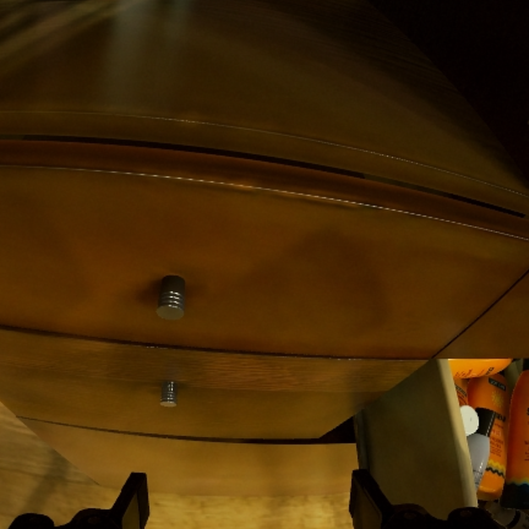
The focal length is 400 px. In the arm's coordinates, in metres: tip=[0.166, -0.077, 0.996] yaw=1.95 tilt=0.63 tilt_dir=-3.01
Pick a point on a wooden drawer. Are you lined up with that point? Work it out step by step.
Wooden drawer: pixel (142, 402)
Spot straight below the gripper: (177, 521)
Gap right in the image ~ -0.061 m
Gap up in the image ~ 0.080 m
Image right, in the arm's axes = (cos(yaw), sin(yaw)) = (cos(1.95), sin(1.95)) = (-0.370, 0.929)
Image up, in the arm's axes = (-sin(yaw), cos(yaw)) = (-0.929, -0.370)
Move = gap right * image right + gap up * image up = -0.061 * (-0.370, 0.929) + 0.080 * (-0.929, -0.370) = (-0.052, -0.086) m
New position = tip + move = (0.166, -0.077) + (-0.052, -0.086) = (0.114, -0.163) m
Length of the move = sqrt((-0.052)**2 + (-0.086)**2) = 0.100 m
Lined up (within 0.02 m)? 0.100 >= 0.02, so no
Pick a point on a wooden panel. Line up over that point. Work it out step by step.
Wooden panel: pixel (316, 459)
Spot straight below the gripper: (177, 521)
Gap right in the image ~ 0.173 m
Gap up in the image ~ 0.077 m
Image right, in the arm's axes = (cos(yaw), sin(yaw)) = (cos(1.95), sin(1.95)) = (-0.370, 0.929)
Image up, in the arm's axes = (-sin(yaw), cos(yaw)) = (-0.929, -0.370)
Move = gap right * image right + gap up * image up = 0.173 * (-0.370, 0.929) + 0.077 * (-0.929, -0.370) = (-0.136, 0.132) m
New position = tip + move = (0.166, -0.077) + (-0.136, 0.132) = (0.030, 0.055) m
Length of the move = sqrt((-0.136)**2 + 0.132**2) = 0.190 m
Lined up to begin with (within 0.02 m)? 0.190 >= 0.02, so no
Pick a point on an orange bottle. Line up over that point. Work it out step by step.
Orange bottle: pixel (528, 452)
Spot straight below the gripper: (177, 521)
Gap right in the image ~ 0.349 m
Gap up in the image ~ 0.018 m
Image right, in the arm's axes = (cos(yaw), sin(yaw)) = (cos(1.95), sin(1.95)) = (-0.370, 0.929)
Image up, in the arm's axes = (-sin(yaw), cos(yaw)) = (-0.929, -0.370)
Move = gap right * image right + gap up * image up = 0.349 * (-0.370, 0.929) + 0.018 * (-0.929, -0.370) = (-0.146, 0.318) m
New position = tip + move = (0.166, -0.077) + (-0.146, 0.318) = (0.020, 0.241) m
Length of the move = sqrt((-0.146)**2 + 0.318**2) = 0.350 m
Lined up to begin with (within 0.02 m)? 0.350 >= 0.02, so no
